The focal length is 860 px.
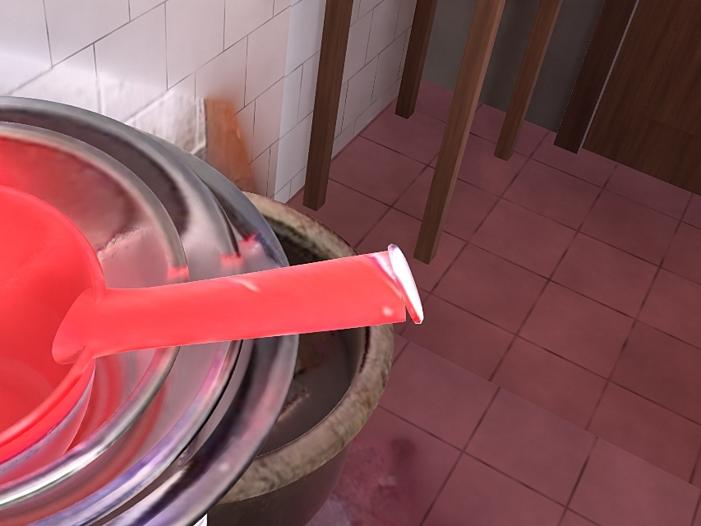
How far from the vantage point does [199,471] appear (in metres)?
0.42

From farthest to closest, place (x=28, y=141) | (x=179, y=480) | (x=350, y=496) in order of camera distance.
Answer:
(x=350, y=496) → (x=28, y=141) → (x=179, y=480)

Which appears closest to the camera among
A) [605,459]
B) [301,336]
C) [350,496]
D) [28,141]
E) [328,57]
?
[28,141]

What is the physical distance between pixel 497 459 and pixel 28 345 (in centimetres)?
115.6

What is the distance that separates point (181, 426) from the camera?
0.44 meters

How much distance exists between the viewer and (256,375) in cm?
46.5

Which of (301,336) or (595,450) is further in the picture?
(595,450)

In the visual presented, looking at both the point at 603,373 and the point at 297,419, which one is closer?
the point at 297,419

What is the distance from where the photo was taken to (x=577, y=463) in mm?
1584

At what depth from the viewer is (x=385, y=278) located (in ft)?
1.34

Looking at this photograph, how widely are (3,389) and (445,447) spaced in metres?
1.12

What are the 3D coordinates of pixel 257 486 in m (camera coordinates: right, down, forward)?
(-0.100, 0.241, 0.926)

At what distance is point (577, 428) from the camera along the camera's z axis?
1.64 m

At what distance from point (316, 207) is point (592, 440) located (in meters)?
0.79

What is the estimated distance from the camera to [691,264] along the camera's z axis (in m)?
2.02

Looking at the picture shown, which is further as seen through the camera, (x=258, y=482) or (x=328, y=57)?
(x=328, y=57)

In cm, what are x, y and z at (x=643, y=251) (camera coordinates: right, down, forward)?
(68.4, -2.8, 203.7)

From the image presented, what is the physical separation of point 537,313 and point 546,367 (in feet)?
0.48

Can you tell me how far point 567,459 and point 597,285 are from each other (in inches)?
19.12

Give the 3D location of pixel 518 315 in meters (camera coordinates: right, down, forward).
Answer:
(0.356, 0.110, 1.835)

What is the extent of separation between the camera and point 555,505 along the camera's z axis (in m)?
1.51

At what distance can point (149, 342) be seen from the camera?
1.398 ft

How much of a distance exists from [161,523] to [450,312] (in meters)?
1.45
